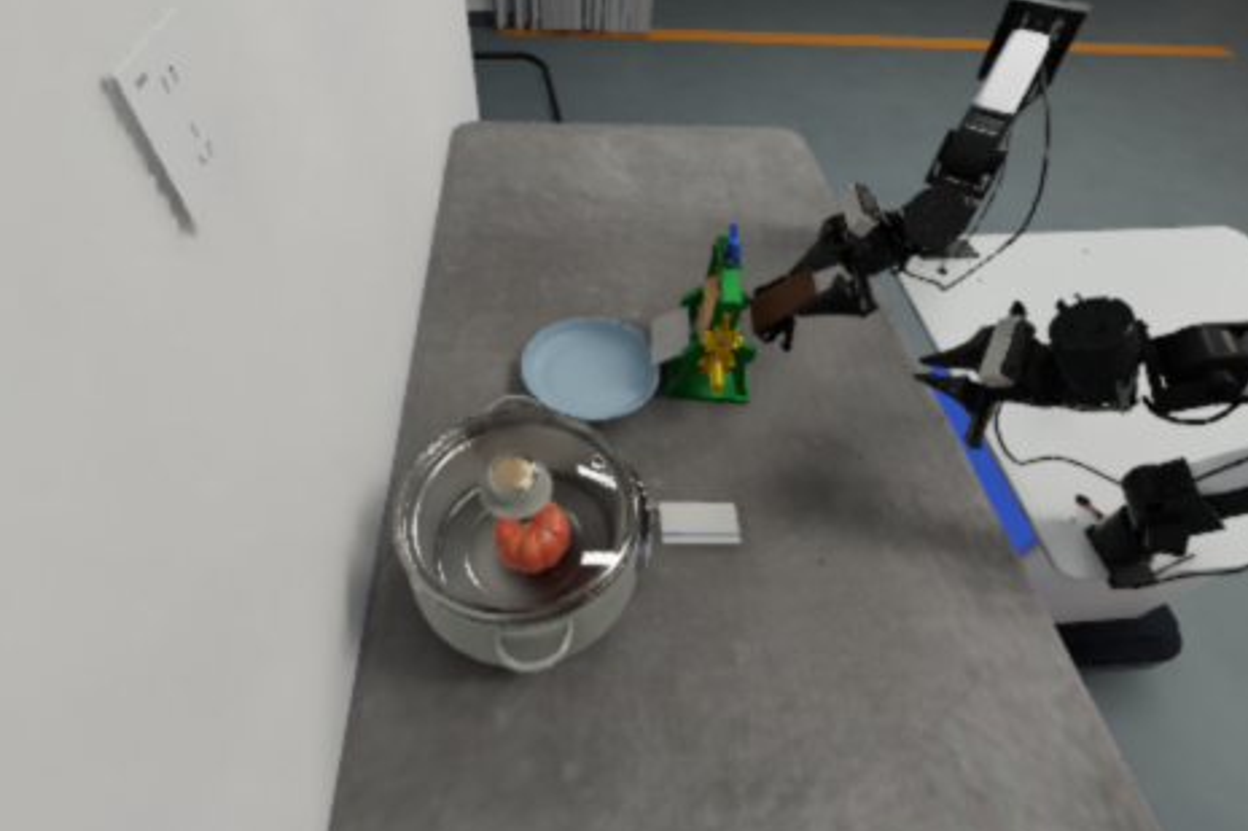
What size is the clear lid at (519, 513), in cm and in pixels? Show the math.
True size ≈ 23.2 cm
Endpoints: (393, 513), (636, 513)
Size in the image = 636 − 393 = 243 px
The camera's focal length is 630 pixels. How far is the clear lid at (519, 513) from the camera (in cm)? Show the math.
Distance from the camera = focal length × true size / size in the image = 630 × 23.2 / 243 = 60.1 cm
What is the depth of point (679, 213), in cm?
118.2
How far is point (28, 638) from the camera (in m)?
0.25
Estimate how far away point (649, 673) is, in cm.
65.8
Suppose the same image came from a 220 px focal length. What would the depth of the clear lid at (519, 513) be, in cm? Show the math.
Distance from the camera = focal length × true size / size in the image = 220 × 23.2 / 243 = 21.0 cm
